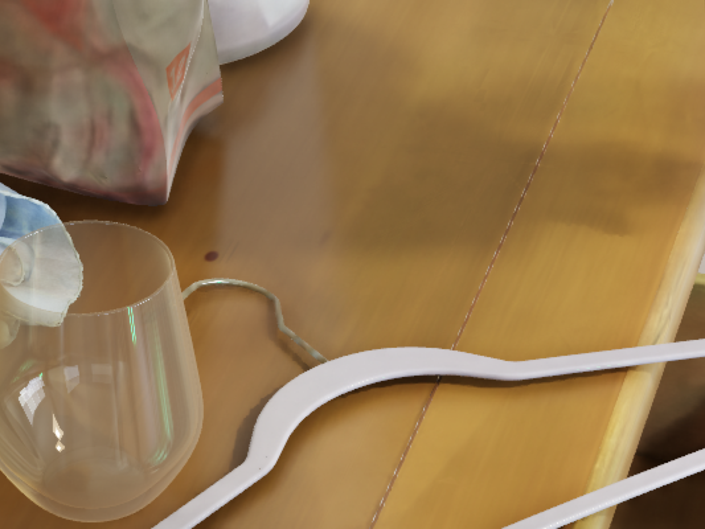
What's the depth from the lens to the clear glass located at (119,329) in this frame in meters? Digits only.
1.17

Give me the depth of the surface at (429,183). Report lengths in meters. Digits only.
1.46

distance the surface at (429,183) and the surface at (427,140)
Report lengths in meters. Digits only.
0.04

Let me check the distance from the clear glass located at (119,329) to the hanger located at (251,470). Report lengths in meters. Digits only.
0.11

